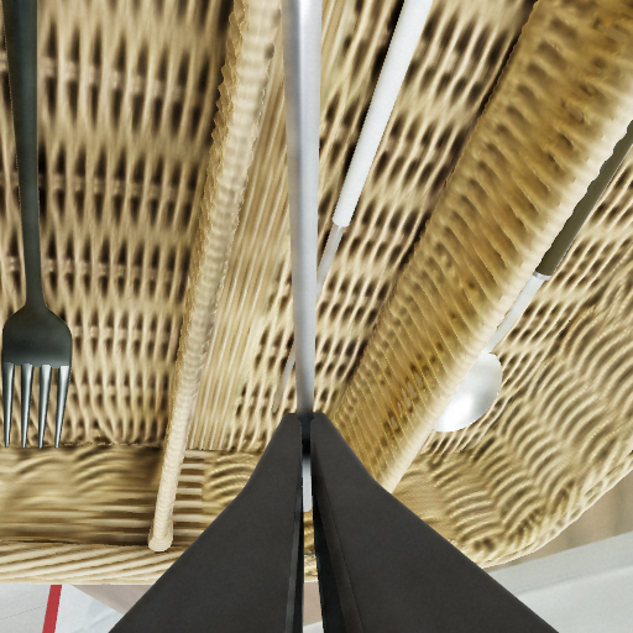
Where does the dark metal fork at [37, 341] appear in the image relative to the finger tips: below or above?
above
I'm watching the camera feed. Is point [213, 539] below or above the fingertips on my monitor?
below
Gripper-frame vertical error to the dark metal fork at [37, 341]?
down 0.034 m
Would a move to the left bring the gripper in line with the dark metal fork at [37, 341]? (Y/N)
Y
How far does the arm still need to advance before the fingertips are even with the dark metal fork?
about 0.096 m
